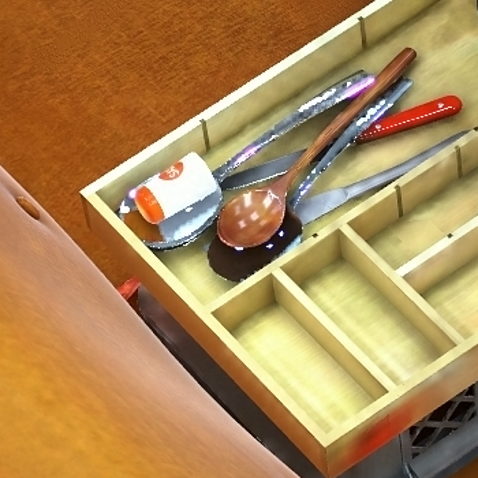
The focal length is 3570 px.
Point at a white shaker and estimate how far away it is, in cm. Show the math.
Location: (186, 180)
Endpoints: (138, 208), (208, 168)
Span in pixels = sqrt((208 - 138)**2 + (208 - 168)**2) = 81 px
Real span ~ 6.0 cm
Distance = focal length * real span / span in pixels = 3570 * 6.0 / 81 = 264.4 cm
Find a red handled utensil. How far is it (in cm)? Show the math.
Location: (384, 130)
Endpoints: (359, 136), (461, 102)
Span in pixels = sqrt((461 - 359)**2 + (136 - 102)**2) = 108 px
Real span ~ 8.2 cm
Distance = focal length * real span / span in pixels = 3570 * 8.2 / 108 = 271.1 cm
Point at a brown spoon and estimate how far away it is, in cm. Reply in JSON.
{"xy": [254, 228], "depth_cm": 263.6}
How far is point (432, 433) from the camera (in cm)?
265.4
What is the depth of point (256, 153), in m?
2.697
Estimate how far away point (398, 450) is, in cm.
261.1
